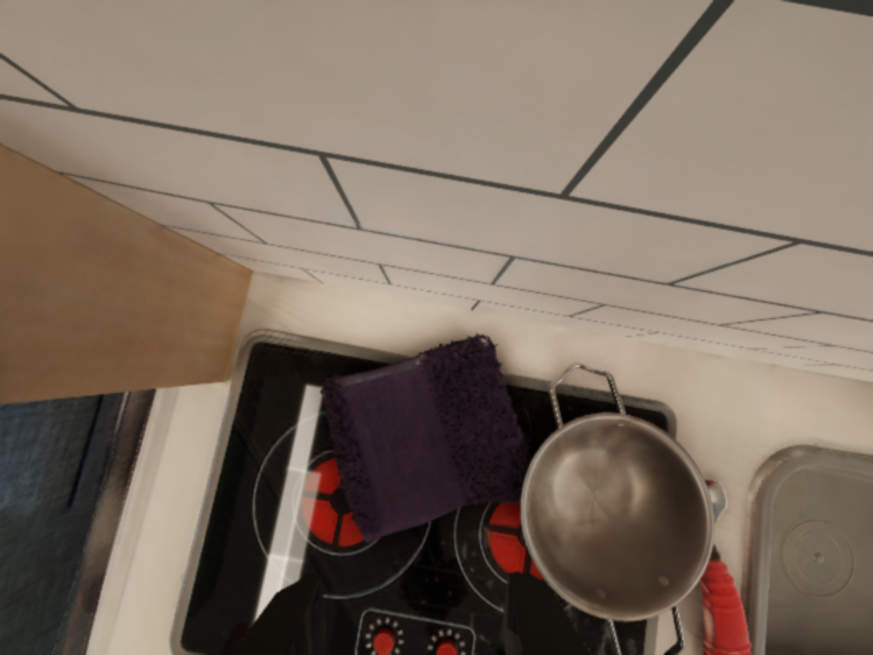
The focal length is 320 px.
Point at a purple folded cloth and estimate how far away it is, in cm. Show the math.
Position in the image: (400, 433)
Endpoints: (337, 465), (513, 412)
Size in pixels = √((513 - 337)² + (465 - 412)²) = 184 px
Real size ≈ 10.1 cm
Distance from the camera = focal length × real size / size in pixels = 320 × 10.1 / 184 = 17.6 cm
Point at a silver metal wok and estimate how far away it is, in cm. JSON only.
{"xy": [632, 530], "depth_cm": 19.2}
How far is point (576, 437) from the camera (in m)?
0.195
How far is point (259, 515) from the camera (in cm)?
19.4
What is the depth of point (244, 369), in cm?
20.2
